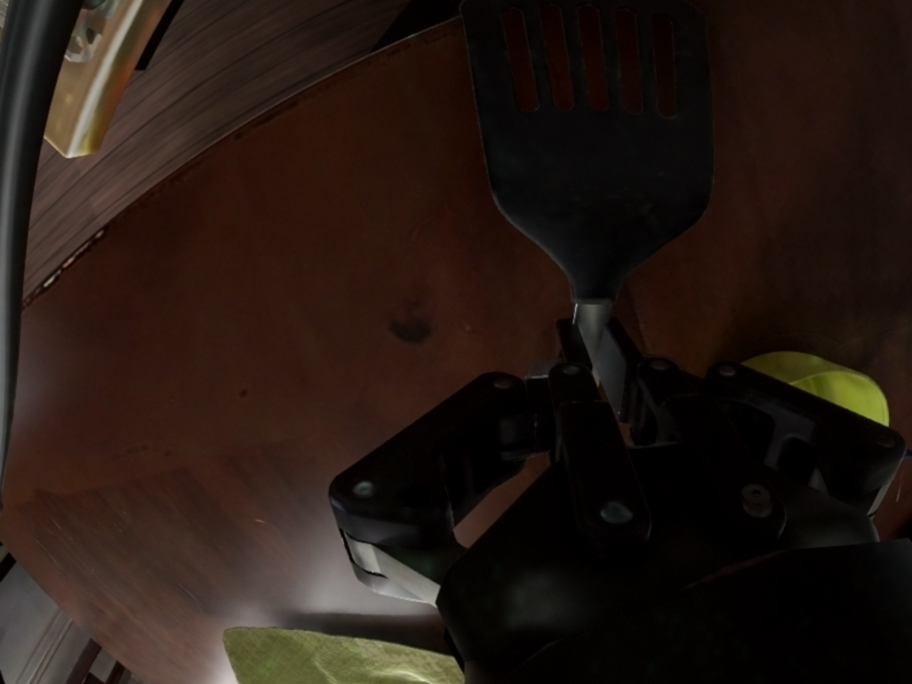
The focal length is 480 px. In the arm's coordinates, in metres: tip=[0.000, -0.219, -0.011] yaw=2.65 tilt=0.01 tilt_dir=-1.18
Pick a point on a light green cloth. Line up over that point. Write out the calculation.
Light green cloth: at (315, 675)
Where the gripper would land: (568, 298)
Error right in the image: about -0.191 m
Error up in the image: about -0.303 m
Image right, in the arm's axes = (cos(yaw), sin(yaw)) = (cos(2.65), sin(2.65)) = (-0.882, 0.472)
Image up, in the arm's axes = (-sin(yaw), cos(yaw)) = (-0.472, -0.882)
Move = error right * image right + error up * image up = -0.191 * (-0.882, 0.472) + (-0.303) * (-0.472, -0.882) = (0.311, 0.177) m
Goal = tip + move = (0.000, -0.219) + (0.311, 0.177) = (0.311, -0.042) m
Length of the move = sqrt(0.311^2 + 0.177^2) = 0.358 m
Lined up already (within 0.02 m)? 0.358 >= 0.02, so no
